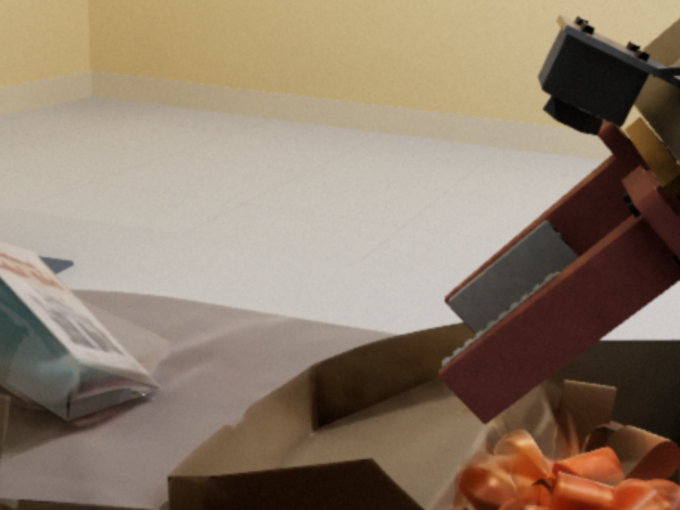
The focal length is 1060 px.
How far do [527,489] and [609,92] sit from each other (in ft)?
0.584

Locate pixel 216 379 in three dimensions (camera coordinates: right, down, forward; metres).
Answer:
(-0.065, 0.068, 0.586)

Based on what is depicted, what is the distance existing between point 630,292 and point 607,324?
1.1cm

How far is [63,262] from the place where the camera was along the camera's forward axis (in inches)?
82.44

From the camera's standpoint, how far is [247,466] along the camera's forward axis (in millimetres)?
473

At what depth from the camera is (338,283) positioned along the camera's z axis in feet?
6.771

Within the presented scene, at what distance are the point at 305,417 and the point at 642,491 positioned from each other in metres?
0.203

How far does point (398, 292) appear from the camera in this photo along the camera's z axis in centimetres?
202.6

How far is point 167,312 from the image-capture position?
0.681m

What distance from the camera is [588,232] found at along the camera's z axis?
1.051 ft

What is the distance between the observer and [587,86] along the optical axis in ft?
0.883

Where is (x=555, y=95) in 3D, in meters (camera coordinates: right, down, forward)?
(0.056, -0.041, 0.271)

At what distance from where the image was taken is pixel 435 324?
186.4cm

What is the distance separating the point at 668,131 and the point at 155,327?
1.488 feet
